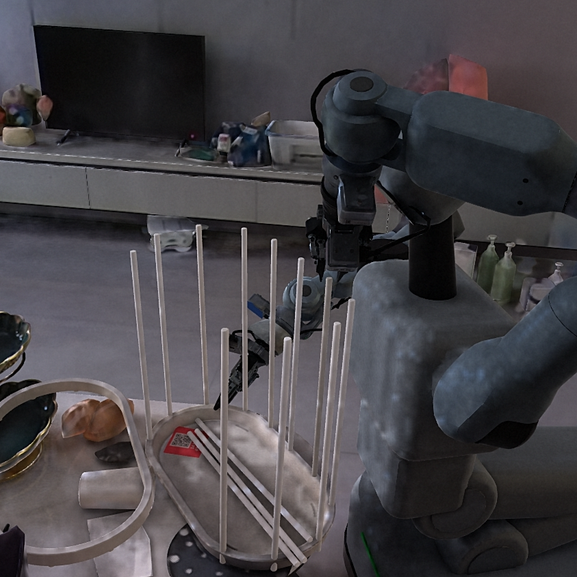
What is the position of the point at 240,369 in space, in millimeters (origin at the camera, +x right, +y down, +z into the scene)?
(-97, 164, 1399)

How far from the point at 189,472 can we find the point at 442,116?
0.815 m

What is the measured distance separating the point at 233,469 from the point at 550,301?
27.84 inches

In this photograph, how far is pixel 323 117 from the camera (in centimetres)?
78.7

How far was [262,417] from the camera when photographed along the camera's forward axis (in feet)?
4.648

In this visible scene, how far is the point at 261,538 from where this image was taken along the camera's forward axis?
43.78 inches

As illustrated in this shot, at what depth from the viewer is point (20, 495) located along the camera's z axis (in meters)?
1.195

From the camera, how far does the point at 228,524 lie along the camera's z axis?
113.8 cm

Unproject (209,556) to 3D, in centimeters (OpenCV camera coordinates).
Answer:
(-12.4, 42.2, 108.0)

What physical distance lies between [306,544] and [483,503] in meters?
0.313

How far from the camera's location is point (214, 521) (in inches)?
45.04

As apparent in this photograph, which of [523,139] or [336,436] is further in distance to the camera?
[336,436]

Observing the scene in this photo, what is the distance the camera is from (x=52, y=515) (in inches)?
45.45

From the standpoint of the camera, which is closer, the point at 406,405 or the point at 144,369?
the point at 406,405

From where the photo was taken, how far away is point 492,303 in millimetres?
1025

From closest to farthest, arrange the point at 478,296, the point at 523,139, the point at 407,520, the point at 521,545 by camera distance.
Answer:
the point at 523,139 < the point at 478,296 < the point at 521,545 < the point at 407,520

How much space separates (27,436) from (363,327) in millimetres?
661
